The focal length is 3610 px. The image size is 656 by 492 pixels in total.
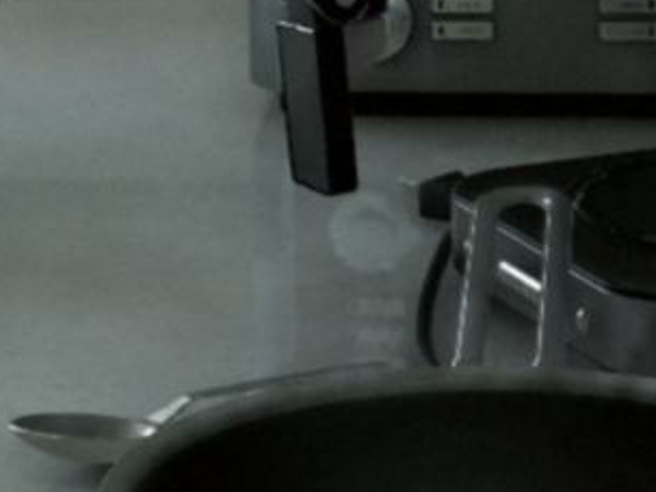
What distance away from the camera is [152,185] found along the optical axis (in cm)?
145.5

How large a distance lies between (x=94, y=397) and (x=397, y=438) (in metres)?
0.33

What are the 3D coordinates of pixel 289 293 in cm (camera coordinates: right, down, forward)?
(-1.4, 1.7, 131.1)

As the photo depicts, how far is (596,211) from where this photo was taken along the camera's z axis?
127.1cm

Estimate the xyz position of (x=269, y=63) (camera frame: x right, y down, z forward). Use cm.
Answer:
(-2.5, -7.7, 153.8)

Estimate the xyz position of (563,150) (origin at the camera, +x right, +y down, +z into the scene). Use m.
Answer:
(0.098, -0.039, 1.497)

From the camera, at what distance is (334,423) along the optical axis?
885 mm

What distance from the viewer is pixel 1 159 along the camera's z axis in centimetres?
149.8

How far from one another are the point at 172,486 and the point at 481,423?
8.7 cm

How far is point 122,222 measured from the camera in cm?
140.4

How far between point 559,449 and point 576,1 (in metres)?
0.65

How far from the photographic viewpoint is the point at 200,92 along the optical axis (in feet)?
5.26

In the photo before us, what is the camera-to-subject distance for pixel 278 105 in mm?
1578

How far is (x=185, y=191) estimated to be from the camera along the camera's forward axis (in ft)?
4.74

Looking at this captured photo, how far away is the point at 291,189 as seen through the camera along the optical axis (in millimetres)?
1446
